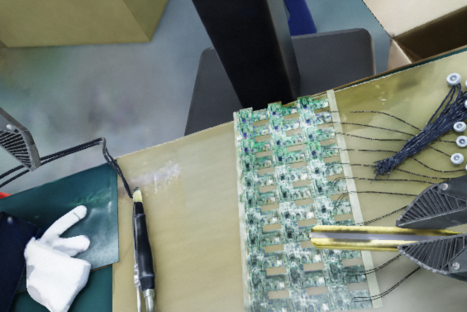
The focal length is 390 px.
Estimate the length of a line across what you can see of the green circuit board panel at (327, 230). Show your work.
Actual size ≈ 26.3 cm
Edge pixels: (316, 97), (334, 311)
Apparent size = √((334 - 316)² + (311 - 97)²) = 215 px
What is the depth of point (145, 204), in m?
0.523
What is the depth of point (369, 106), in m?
0.497
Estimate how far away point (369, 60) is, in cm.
113.1
